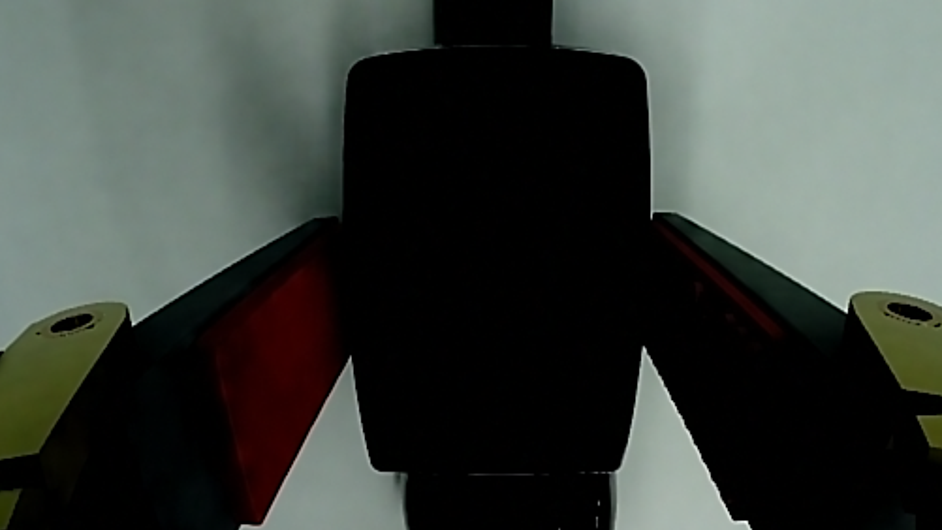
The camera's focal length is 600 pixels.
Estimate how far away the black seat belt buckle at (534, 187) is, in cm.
9.0
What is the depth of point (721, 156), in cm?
10.9
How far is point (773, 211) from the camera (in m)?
0.115
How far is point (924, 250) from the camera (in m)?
0.119
